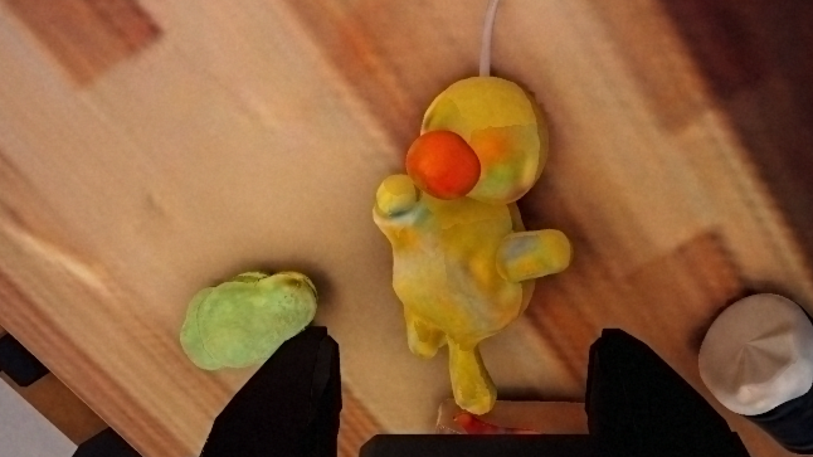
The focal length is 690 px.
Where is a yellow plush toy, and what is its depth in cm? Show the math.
Pixel: (467, 233)
Opposite edges: (376, 198), (542, 169)
Size in pixels = √((542 - 376)² + (198 - 169)²) = 169 px
Real size ≈ 4.1 cm
Distance = focal length · real size / size in pixels = 690 · 4.1 / 169 = 16.7 cm
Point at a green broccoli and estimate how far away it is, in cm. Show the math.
Pixel: (285, 304)
Opposite edges: (182, 325), (315, 312)
Size in pixels = √((315 - 182)² + (325 - 312)²) = 134 px
Real size ≈ 3.6 cm
Distance = focal length · real size / size in pixels = 690 · 3.6 / 134 = 18.5 cm
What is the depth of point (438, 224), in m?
0.162
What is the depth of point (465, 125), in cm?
15.6
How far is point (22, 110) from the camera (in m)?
0.186
